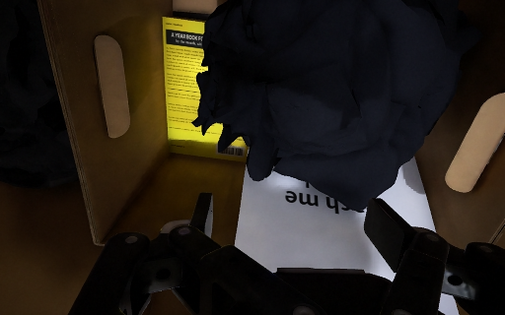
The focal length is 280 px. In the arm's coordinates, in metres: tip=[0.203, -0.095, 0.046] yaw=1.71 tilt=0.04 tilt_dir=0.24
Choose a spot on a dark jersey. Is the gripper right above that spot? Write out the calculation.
Dark jersey: at (292, 64)
Where the gripper would land: (267, 142)
Gap right in the image ≈ 0.011 m
Gap up in the image ≈ 0.076 m
Image right, in the arm's axes = (cos(yaw), sin(yaw)) = (cos(1.71), sin(1.71)) = (-0.139, 0.990)
Image up, in the arm's axes = (-sin(yaw), cos(yaw)) = (-0.990, -0.139)
Move = gap right × image right + gap up × image up = 0.011 × (-0.139, 0.990) + 0.076 × (-0.990, -0.139) = (-0.077, 0.000) m
Goal = tip + move = (0.203, -0.095) + (-0.077, 0.000) = (0.126, -0.095) m
Length of the move = √((-0.077)² + 0.000²) = 0.077 m
Lined up (within 0.02 m)? 0.077 ≥ 0.02, so no
